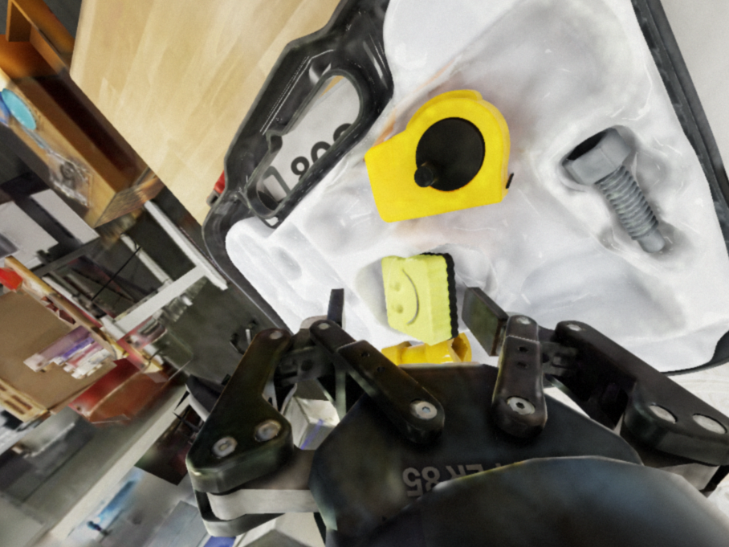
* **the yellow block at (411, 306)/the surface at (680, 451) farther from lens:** The yellow block at (411, 306)
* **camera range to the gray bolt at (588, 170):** 106 mm
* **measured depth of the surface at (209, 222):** 232 mm
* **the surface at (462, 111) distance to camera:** 120 mm
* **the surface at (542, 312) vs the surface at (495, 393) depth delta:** 101 mm
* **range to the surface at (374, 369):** 88 mm
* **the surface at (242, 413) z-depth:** 77 mm
